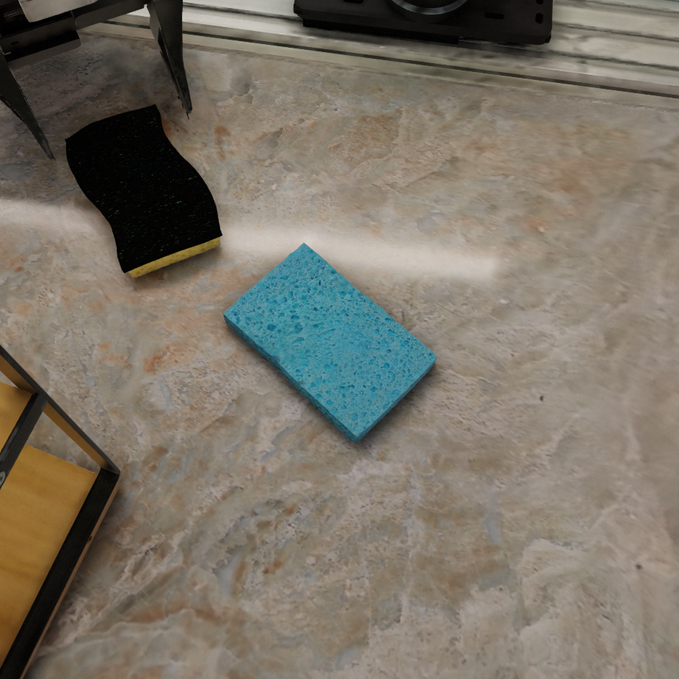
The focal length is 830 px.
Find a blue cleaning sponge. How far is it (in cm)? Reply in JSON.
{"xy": [318, 307], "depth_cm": 54.5}
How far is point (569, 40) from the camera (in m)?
0.669
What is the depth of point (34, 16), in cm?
47.8
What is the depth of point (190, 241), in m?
0.549
